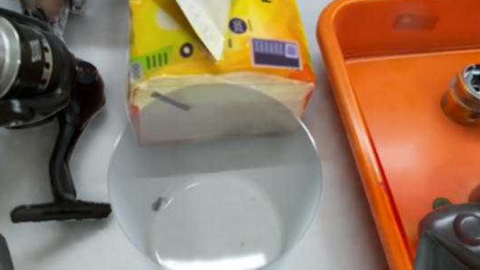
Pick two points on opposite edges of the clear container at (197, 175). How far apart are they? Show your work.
Real size ≈ 8.5 cm
Edges: (107, 175), (322, 175)
Size in pixels = 322 - 107 = 215 px
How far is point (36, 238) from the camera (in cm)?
23.6
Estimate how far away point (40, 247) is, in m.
0.23
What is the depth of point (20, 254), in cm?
23.1
